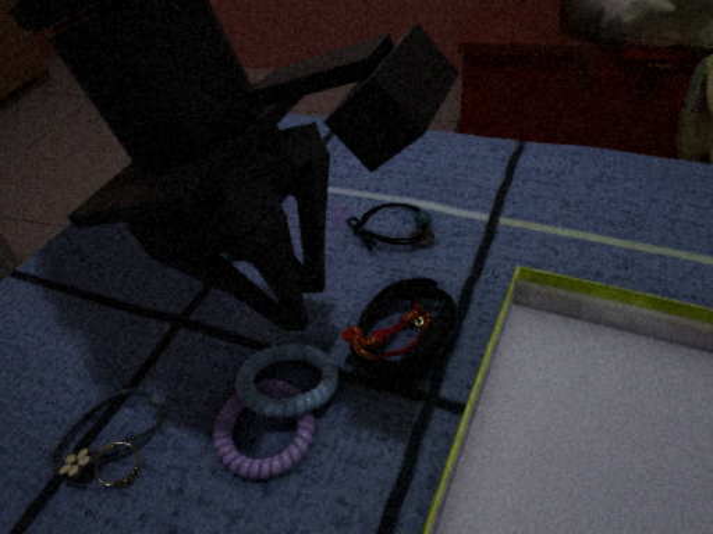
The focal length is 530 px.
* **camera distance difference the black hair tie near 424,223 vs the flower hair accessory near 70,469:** 12.1 cm.
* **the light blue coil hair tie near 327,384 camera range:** 28.6 cm.
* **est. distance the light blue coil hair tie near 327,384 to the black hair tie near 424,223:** 15.1 cm.
